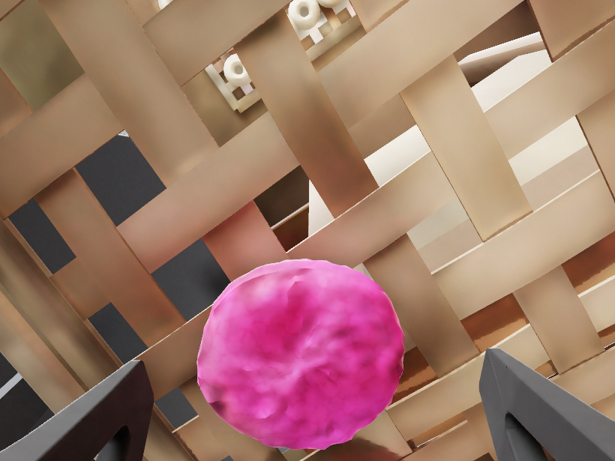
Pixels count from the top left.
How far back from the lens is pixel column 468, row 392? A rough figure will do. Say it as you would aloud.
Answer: six inches
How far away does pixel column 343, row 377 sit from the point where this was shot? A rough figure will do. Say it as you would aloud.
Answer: five inches
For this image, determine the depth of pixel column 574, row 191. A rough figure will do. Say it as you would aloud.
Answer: five inches
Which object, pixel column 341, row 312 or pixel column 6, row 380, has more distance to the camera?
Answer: pixel column 6, row 380
